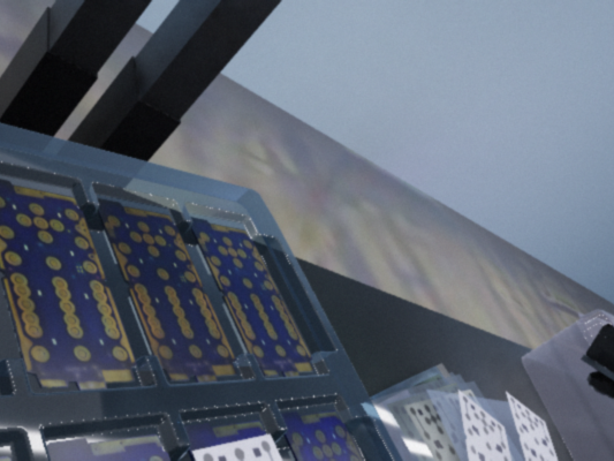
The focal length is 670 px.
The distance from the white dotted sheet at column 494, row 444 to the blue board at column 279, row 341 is 6.6 inches.
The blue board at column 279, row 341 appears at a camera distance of 12.9 inches.
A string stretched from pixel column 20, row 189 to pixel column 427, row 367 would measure 11.4 inches.
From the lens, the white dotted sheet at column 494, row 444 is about 16.1 inches away.
